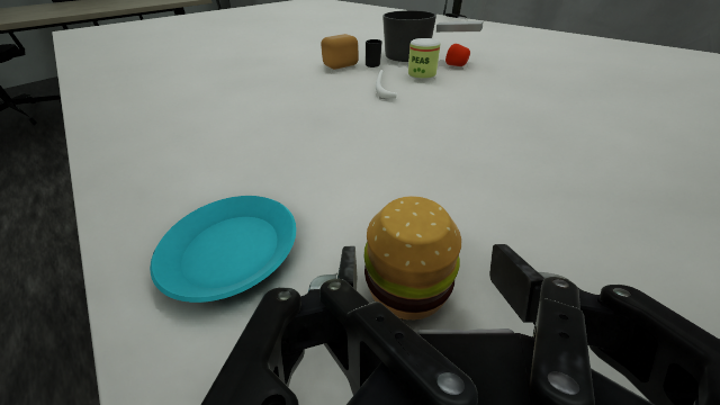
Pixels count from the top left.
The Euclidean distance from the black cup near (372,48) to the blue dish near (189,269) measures 18.0 inches.
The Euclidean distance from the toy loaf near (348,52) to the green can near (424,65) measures 5.5 inches.
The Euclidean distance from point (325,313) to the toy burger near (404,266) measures 1.8 inches.
